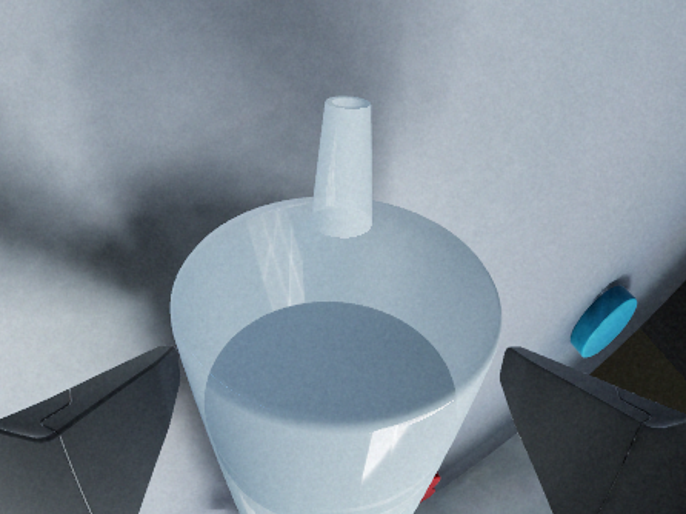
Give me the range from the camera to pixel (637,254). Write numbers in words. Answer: Two hundred thirty-seven millimetres
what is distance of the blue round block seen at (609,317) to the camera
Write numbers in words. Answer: Two hundred thirty-eight millimetres
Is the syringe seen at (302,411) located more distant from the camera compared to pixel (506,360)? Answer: No
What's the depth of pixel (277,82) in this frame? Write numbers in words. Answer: Ninety-three millimetres
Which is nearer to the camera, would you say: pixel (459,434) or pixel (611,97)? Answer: Pixel (611,97)
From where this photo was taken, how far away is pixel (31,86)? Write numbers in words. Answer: Sixty-eight millimetres
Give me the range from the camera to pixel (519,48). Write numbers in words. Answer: One hundred thirteen millimetres
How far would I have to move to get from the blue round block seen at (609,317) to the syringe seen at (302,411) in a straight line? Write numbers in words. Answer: Two hundred forty-eight millimetres
